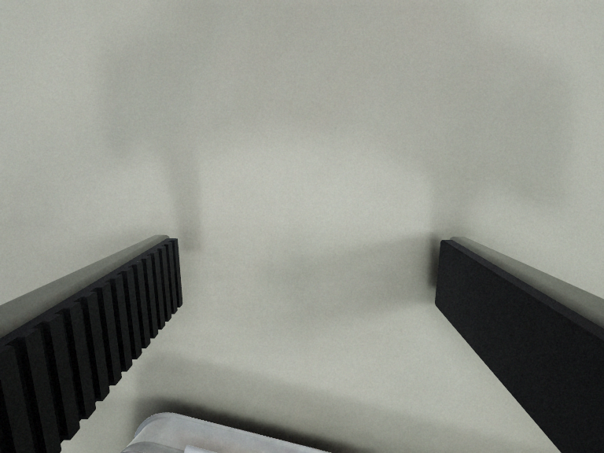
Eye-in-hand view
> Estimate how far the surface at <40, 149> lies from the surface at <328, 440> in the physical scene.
152 millimetres.
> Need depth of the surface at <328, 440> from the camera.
115 millimetres.
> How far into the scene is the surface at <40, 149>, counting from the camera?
128 millimetres.
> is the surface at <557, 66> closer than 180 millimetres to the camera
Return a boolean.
True
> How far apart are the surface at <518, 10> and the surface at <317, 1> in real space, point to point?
58 millimetres.
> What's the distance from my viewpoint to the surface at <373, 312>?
109 millimetres.
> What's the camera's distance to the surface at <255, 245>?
115 millimetres.
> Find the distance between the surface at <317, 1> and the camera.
105 millimetres.
